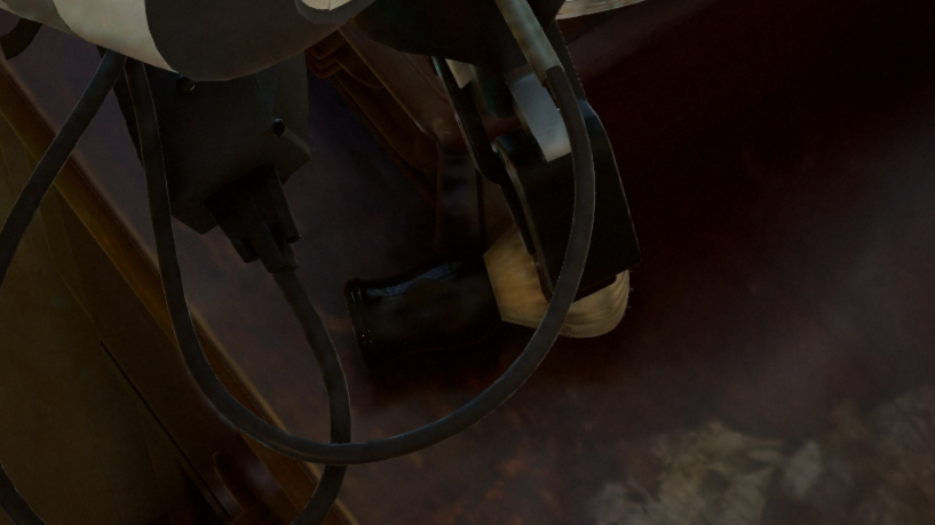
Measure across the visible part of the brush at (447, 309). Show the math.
Actual size ≈ 3.6 cm
Opposite edges: (430, 256), (460, 347)
Size in pixels = √((460 - 430)² + (347 - 256)²) = 96 px
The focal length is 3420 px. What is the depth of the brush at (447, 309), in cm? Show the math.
Distance = focal length · actual size / size in pixels = 3420 · 3.6 / 96 = 128.2 cm
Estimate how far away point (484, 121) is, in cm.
121.3
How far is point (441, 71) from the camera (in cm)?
93.9
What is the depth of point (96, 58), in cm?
137.2
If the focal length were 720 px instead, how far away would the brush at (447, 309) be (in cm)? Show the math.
Distance = focal length · actual size / size in pixels = 720 · 3.6 / 96 = 27.0 cm
